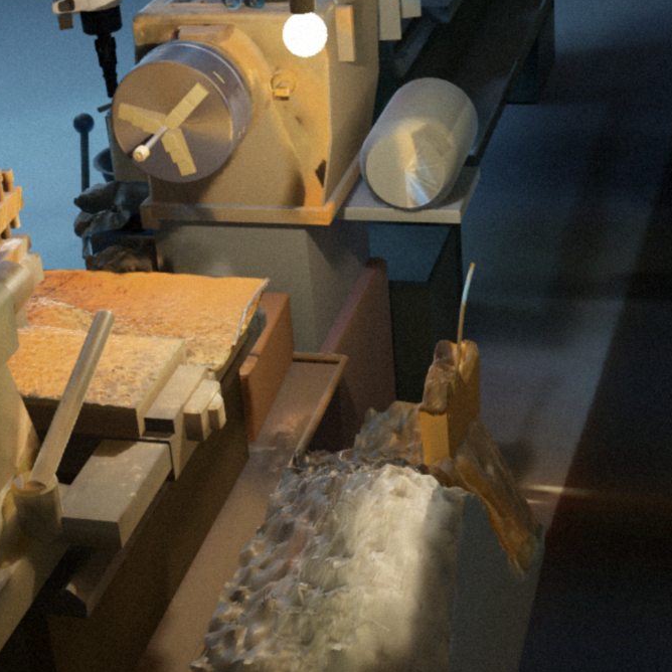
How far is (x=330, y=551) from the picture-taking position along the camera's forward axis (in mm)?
2133

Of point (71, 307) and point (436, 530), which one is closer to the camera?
point (436, 530)

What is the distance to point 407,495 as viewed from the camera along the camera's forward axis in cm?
210.2

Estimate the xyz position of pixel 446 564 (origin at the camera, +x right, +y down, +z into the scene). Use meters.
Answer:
(0.146, 0.303, 2.104)

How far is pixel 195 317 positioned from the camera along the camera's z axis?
229.8cm

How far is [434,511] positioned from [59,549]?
19.97 inches

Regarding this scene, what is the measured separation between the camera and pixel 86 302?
237.1 cm

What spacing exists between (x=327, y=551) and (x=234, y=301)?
0.416 m

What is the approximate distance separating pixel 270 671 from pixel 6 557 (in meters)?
0.435

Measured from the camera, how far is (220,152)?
98.04 inches

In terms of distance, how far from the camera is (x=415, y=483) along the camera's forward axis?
6.971 feet

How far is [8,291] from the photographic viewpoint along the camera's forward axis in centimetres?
188.5

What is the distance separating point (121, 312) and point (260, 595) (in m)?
0.474

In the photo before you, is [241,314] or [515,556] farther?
[515,556]

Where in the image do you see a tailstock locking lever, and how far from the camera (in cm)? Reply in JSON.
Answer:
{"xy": [77, 388], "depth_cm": 191.3}

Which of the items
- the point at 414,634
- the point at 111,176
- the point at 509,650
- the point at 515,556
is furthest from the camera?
the point at 111,176

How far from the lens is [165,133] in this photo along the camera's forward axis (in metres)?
2.463

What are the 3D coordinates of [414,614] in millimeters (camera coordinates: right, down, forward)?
(103, 363, 2075)
